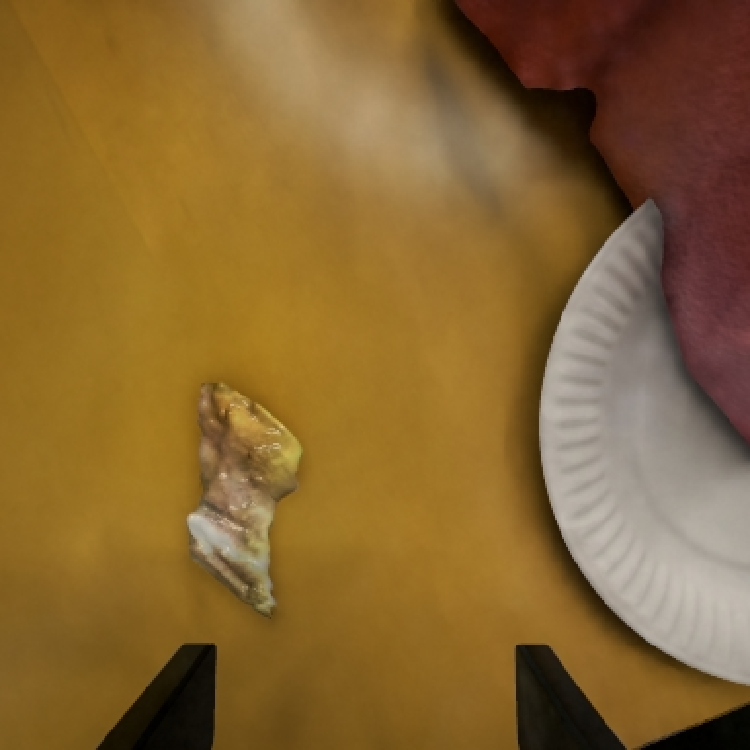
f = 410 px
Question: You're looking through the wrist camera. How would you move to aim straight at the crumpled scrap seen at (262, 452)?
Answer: 0.046 metres left / 0.042 metres up.

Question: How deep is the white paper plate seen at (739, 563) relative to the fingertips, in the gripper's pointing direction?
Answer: 0.088 metres.

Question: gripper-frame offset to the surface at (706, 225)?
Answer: 0.119 metres right / 0.126 metres up / 0.042 metres forward.

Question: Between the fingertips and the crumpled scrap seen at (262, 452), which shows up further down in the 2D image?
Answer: The fingertips.

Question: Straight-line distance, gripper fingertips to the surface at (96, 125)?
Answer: 0.223 metres.

